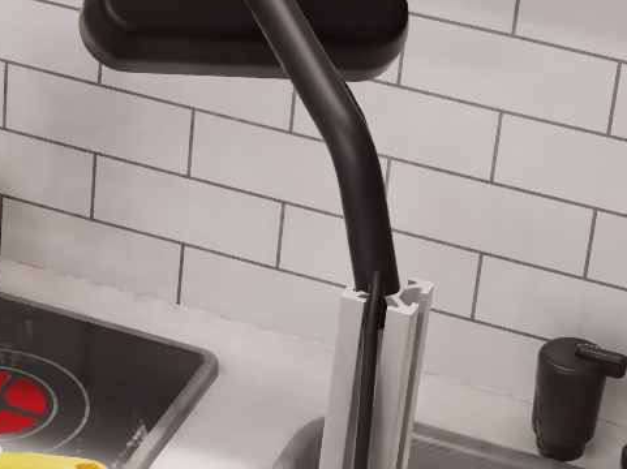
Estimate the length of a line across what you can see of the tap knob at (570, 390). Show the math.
True span ≈ 4.9 cm
Opposite edges: (550, 442), (590, 341)
Apparent span = sqrt((590 - 550)^2 + (442 - 341)^2) = 109 px
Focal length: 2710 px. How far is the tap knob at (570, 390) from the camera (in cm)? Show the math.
Depth = focal length * true span / apparent span = 2710 * 4.9 / 109 = 121.8 cm
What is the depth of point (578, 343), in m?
1.23
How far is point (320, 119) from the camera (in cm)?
71.8
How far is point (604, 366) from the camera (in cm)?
121.2
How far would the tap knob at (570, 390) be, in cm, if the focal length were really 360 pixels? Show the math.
Depth = focal length * true span / apparent span = 360 * 4.9 / 109 = 16.2 cm
